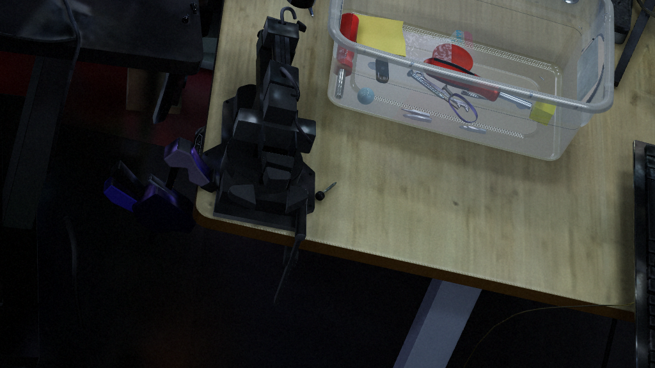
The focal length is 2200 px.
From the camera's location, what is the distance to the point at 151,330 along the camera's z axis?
146.22 inches

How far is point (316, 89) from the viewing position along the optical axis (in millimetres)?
3045

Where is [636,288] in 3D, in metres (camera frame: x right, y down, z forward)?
(0.400, 0.135, 2.851)

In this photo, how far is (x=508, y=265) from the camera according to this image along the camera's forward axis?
114.34 inches

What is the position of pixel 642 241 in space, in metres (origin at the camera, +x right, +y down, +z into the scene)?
(0.417, 0.077, 2.914)

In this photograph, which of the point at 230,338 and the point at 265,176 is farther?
the point at 230,338

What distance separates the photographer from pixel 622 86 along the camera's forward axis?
3219 mm

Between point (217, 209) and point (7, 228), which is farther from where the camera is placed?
point (7, 228)

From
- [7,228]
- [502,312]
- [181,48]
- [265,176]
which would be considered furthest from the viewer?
[502,312]

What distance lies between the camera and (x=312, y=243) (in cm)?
284.8

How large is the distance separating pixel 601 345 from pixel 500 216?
1.057 metres

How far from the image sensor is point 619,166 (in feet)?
10.158

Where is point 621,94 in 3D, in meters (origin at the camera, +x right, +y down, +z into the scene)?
(0.428, -0.130, 3.205)

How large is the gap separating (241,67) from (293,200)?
33.6 cm

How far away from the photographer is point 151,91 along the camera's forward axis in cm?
408.6

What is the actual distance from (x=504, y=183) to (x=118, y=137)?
1178 millimetres

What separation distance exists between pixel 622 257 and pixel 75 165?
1290 millimetres

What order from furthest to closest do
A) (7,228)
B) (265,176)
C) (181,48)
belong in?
1. (7,228)
2. (181,48)
3. (265,176)

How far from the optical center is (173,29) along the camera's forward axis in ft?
10.094

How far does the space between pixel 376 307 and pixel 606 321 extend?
0.439 metres

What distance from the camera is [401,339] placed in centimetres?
384.5

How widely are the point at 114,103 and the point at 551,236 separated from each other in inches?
51.95

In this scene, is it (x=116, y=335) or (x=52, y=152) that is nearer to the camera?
(x=52, y=152)
